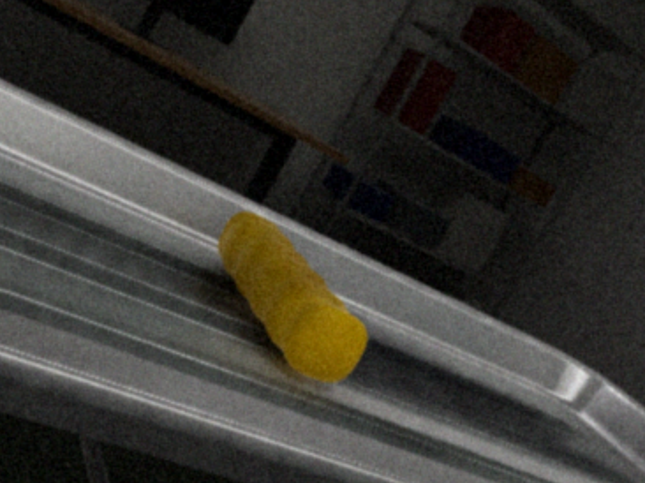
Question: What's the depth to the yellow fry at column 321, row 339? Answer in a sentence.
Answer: The distance between the lens and the yellow fry at column 321, row 339 is 14.3 centimetres.

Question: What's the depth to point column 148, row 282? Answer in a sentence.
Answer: The distance between the lens and point column 148, row 282 is 14.6 centimetres.

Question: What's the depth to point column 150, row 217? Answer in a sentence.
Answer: The distance between the lens and point column 150, row 217 is 19.8 centimetres.

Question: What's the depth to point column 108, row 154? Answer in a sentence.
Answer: The distance between the lens and point column 108, row 154 is 19.5 centimetres.

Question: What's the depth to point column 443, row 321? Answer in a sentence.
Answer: The distance between the lens and point column 443, row 321 is 23.7 centimetres.

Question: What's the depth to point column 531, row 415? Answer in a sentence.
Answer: The distance between the lens and point column 531, row 415 is 21.4 centimetres.

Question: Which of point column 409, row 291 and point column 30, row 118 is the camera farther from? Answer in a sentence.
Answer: Of point column 409, row 291 and point column 30, row 118, the one farther from the camera is point column 409, row 291.

